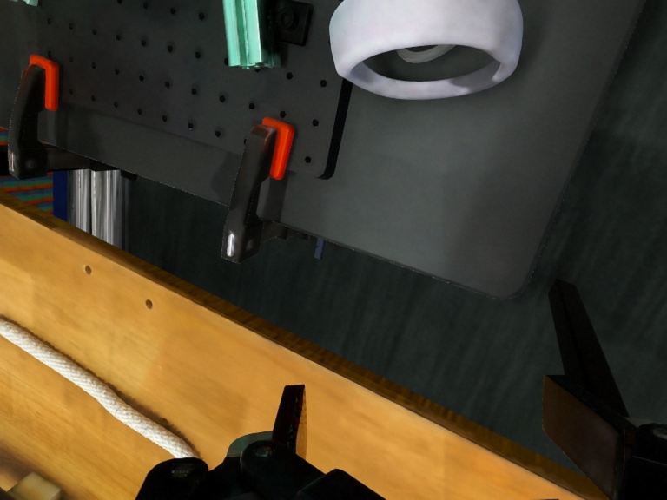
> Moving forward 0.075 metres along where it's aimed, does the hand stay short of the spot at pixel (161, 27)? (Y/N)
Y
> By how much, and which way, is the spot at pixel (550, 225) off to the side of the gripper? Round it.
0.10 metres to the right
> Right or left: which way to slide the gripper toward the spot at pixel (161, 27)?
left
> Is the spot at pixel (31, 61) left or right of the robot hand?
left
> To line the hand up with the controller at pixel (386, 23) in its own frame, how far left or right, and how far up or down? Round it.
0.01 metres to the left and 0.15 metres up
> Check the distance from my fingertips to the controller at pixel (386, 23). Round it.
about 0.15 metres
